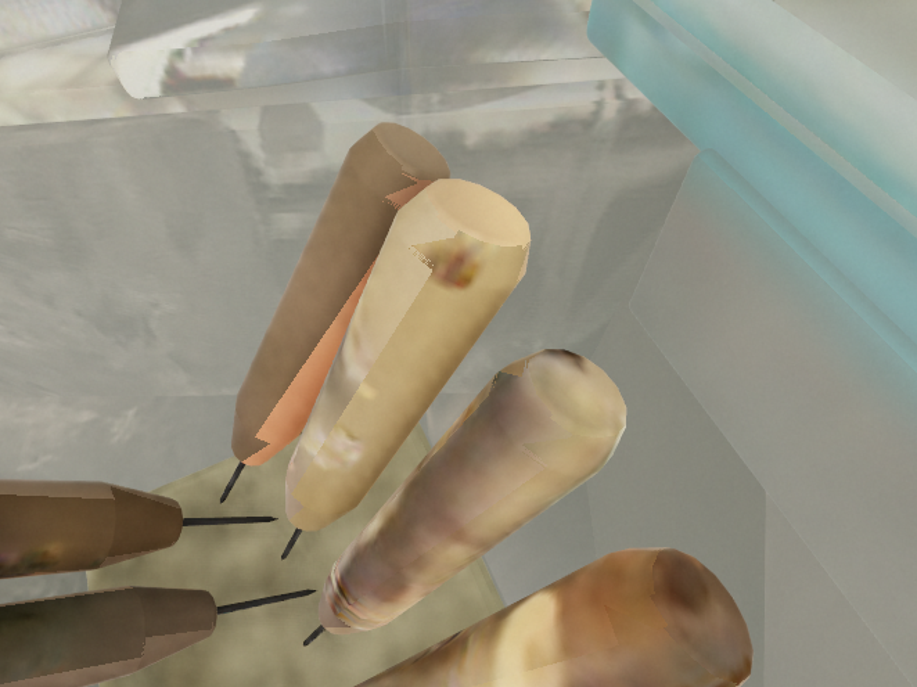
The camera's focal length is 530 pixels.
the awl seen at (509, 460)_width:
1.8 cm
